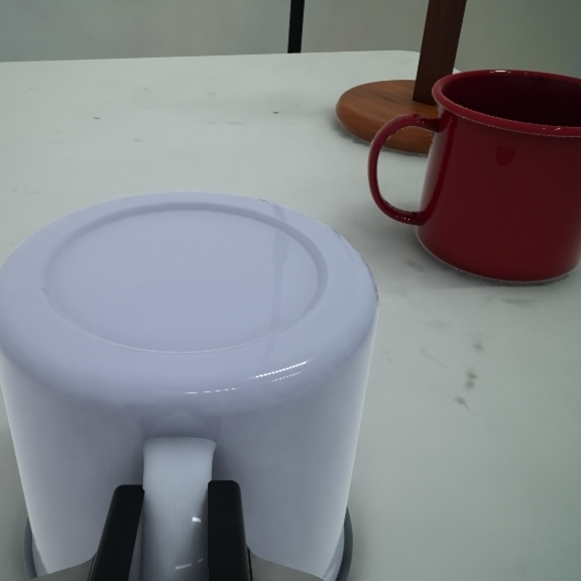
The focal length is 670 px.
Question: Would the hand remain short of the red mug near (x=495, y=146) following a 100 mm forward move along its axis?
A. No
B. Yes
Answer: B

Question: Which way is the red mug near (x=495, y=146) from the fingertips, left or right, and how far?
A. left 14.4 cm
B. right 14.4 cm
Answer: B

